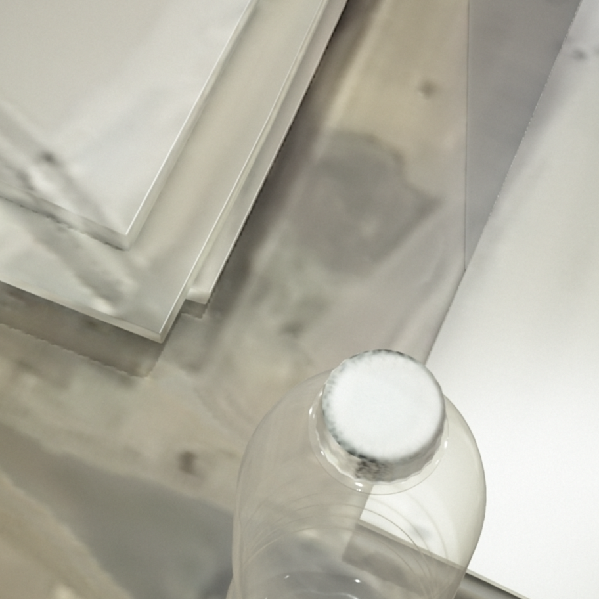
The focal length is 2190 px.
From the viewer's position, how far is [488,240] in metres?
0.714

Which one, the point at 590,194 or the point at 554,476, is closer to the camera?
the point at 554,476

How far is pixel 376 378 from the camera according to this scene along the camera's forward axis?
1.605 ft

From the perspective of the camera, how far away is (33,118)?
0.709 meters

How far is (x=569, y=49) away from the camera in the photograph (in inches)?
29.43

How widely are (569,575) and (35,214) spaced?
20.4cm

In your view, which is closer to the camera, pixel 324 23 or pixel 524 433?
pixel 524 433

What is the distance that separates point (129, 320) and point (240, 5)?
0.115 meters

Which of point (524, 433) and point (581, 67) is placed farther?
point (581, 67)

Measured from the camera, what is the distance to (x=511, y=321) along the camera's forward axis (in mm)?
701

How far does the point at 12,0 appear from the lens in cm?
72.7

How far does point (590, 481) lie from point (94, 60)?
21.1 cm

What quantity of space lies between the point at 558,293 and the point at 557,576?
95 millimetres

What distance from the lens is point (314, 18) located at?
2.408ft

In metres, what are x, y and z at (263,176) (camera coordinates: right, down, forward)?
(-0.012, -0.041, 0.723)

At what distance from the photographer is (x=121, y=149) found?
705 mm

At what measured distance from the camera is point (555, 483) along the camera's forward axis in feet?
2.228

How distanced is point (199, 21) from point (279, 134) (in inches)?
1.80

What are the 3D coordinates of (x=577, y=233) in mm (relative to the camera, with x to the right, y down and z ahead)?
(91, -22, 717)

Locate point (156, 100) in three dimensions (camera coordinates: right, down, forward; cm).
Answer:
(-4.6, -6.5, 71.2)
